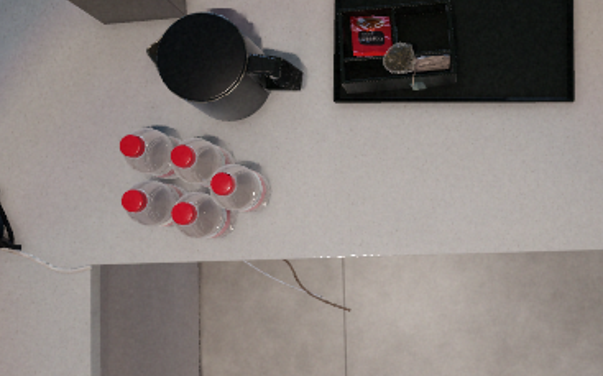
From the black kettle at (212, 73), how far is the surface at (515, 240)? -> about 1.6 feet
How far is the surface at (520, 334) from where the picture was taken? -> about 7.0 feet
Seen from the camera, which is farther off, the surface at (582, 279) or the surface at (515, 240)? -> the surface at (582, 279)
